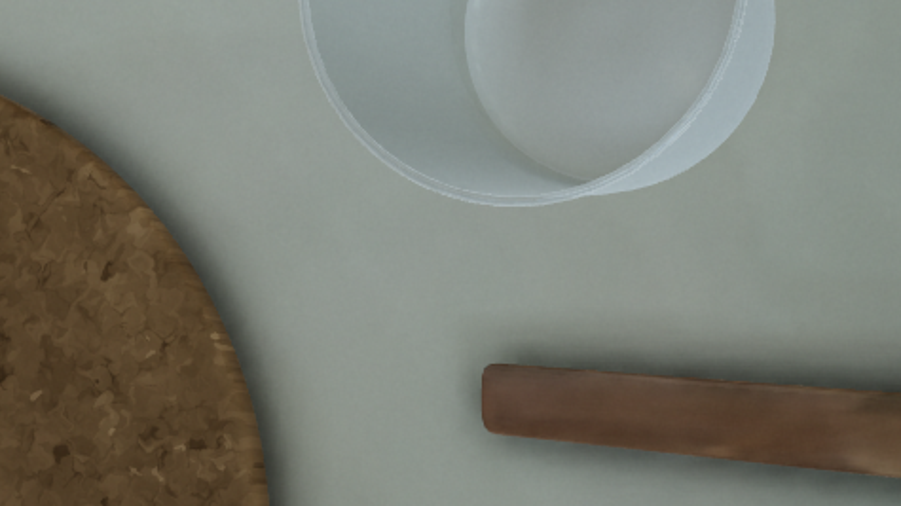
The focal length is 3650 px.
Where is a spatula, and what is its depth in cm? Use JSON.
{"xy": [731, 412], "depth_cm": 64.6}
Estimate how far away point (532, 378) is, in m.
0.66
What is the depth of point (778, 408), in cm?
64.3
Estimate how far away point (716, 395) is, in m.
0.65
